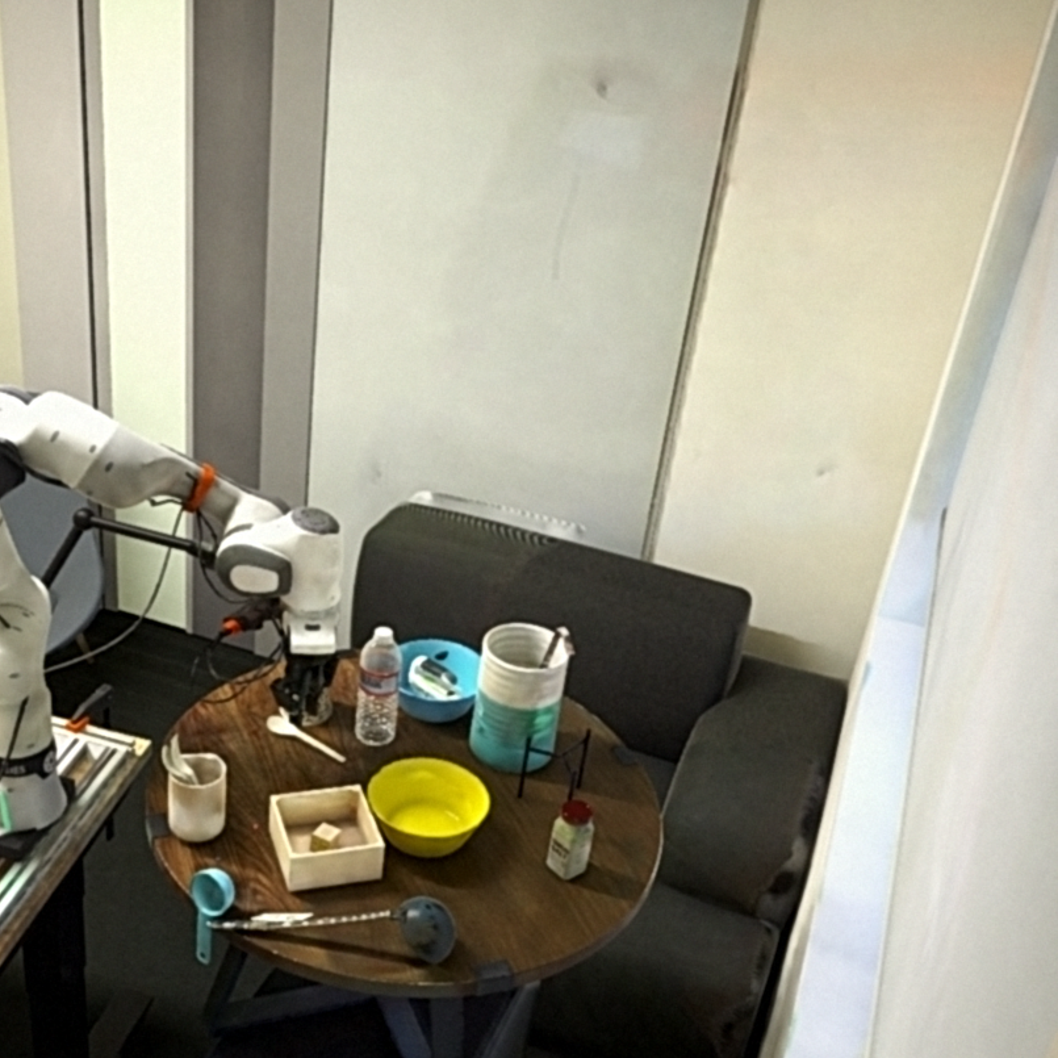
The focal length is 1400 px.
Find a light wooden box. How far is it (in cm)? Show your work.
Location: (299, 827)
Endpoints: (273, 844), (378, 830)
Span in pixels = sqrt((378 - 273)^2 + (844 - 830)^2) = 106 px
Real span ≈ 15.1 cm
Depth = focal length * real span / span in pixels = 1400 * 15.1 / 106 = 199.4 cm
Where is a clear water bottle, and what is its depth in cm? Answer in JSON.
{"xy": [368, 713], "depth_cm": 216.0}
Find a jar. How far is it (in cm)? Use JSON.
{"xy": [560, 858], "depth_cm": 195.7}
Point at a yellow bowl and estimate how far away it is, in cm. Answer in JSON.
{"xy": [414, 789], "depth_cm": 207.1}
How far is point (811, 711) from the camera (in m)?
3.21
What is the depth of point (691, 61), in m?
3.00
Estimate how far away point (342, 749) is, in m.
2.18
